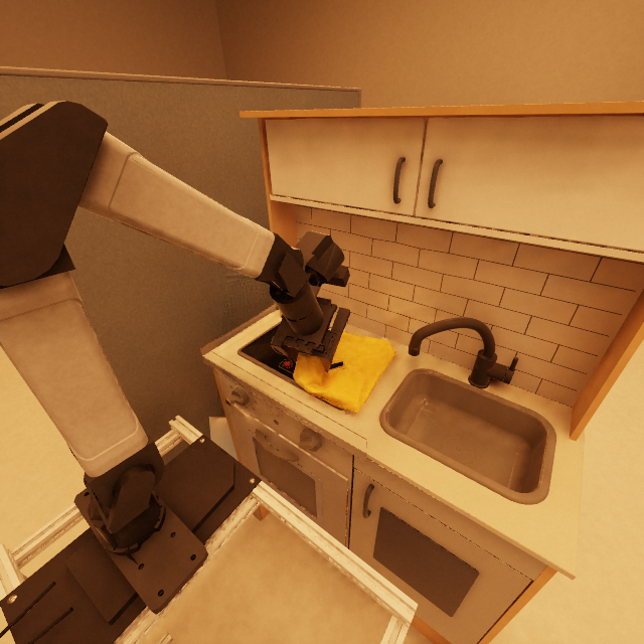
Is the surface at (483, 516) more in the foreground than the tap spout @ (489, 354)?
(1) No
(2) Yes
(2) Yes

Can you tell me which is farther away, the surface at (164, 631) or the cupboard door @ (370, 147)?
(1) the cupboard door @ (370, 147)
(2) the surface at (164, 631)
(2) the surface at (164, 631)

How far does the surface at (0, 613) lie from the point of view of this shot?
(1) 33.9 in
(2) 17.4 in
(1) 33.9 in

